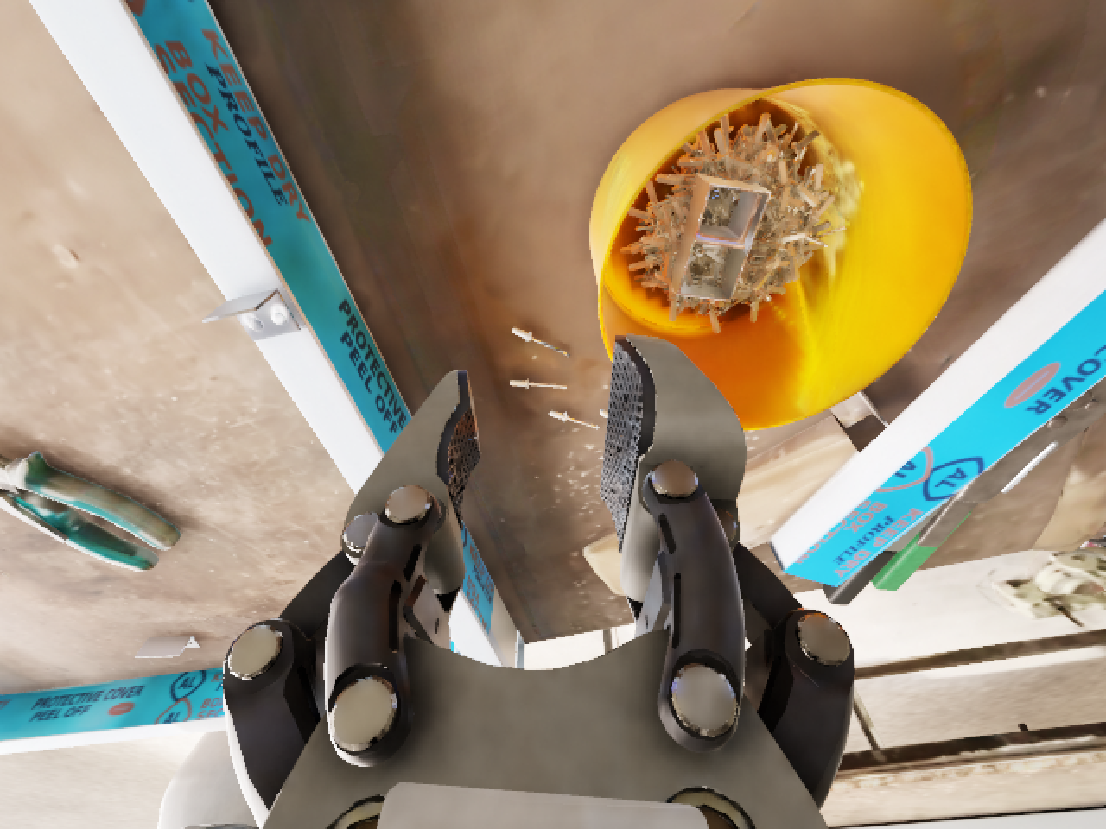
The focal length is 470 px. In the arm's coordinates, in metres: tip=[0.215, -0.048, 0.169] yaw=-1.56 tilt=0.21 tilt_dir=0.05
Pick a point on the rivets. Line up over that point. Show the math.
Rivets: at (754, 145)
Going straight down, the gripper lands at: (542, 239)
Error right in the picture ≈ 0.087 m
Error up in the picture ≈ 0.041 m
Picture right, in the arm's axes = (cos(yaw), sin(yaw)) = (cos(-1.56), sin(-1.56)) = (0.011, -1.000)
Picture up, in the arm's axes = (-sin(yaw), cos(yaw)) = (1.000, 0.011)
Move = error right × picture right + error up × picture up = 0.087 × (0.011, -1.000) + 0.041 × (1.000, 0.011) = (0.042, -0.087) m
New position = tip + move = (0.215, -0.048) + (0.042, -0.087) = (0.257, -0.135) m
Distance to move = √(0.042² + (-0.087)²) = 0.097 m
Lined up before moving (within 0.02 m)? 0.097 ≥ 0.02, so no
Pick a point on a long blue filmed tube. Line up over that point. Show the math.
Long blue filmed tube: at (909, 458)
Going straight down, the gripper lands at: (542, 239)
Error right in the picture ≈ 0.194 m
Error up in the picture ≈ -0.106 m
Picture right, in the arm's axes = (cos(yaw), sin(yaw)) = (cos(-1.56), sin(-1.56)) = (0.011, -1.000)
Picture up, in the arm's axes = (-sin(yaw), cos(yaw)) = (1.000, 0.011)
Move = error right × picture right + error up × picture up = 0.194 × (0.011, -1.000) + (-0.106) × (1.000, 0.011) = (-0.104, -0.195) m
New position = tip + move = (0.215, -0.048) + (-0.104, -0.195) = (0.111, -0.243) m
Distance to move = √((-0.104)² + (-0.195)²) = 0.221 m
Lined up before moving (within 0.02 m)? 0.221 ≥ 0.02, so no
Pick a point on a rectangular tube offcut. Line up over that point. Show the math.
Rectangular tube offcut: at (695, 202)
Going straight down, the gripper lands at: (542, 239)
Error right in the picture ≈ 0.064 m
Error up in the picture ≈ 0.022 m
Picture right, in the arm's axes = (cos(yaw), sin(yaw)) = (cos(-1.56), sin(-1.56)) = (0.011, -1.000)
Picture up, in the arm's axes = (-sin(yaw), cos(yaw)) = (1.000, 0.011)
Move = error right × picture right + error up × picture up = 0.064 × (0.011, -1.000) + 0.022 × (1.000, 0.011) = (0.023, -0.064) m
New position = tip + move = (0.215, -0.048) + (0.023, -0.064) = (0.238, -0.112) m
Distance to move = √(0.023² + (-0.064)²) = 0.068 m
Lined up before moving (within 0.02 m)? 0.068 ≥ 0.02, so no
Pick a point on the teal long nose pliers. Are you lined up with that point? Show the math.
Teal long nose pliers: at (54, 489)
Going straight down, the gripper lands at: (542, 239)
Error right in the picture ≈ -0.326 m
Error up in the picture ≈ -0.144 m
Picture right, in the arm's axes = (cos(yaw), sin(yaw)) = (cos(-1.56), sin(-1.56)) = (0.011, -1.000)
Picture up, in the arm's axes = (-sin(yaw), cos(yaw)) = (1.000, 0.011)
Move = error right × picture right + error up × picture up = -0.326 × (0.011, -1.000) + (-0.144) × (1.000, 0.011) = (-0.148, 0.324) m
New position = tip + move = (0.215, -0.048) + (-0.148, 0.324) = (0.067, 0.276) m
Distance to move = √((-0.148)² + 0.324²) = 0.356 m
Lined up (within 0.02 m)? 0.356 ≥ 0.02, so no
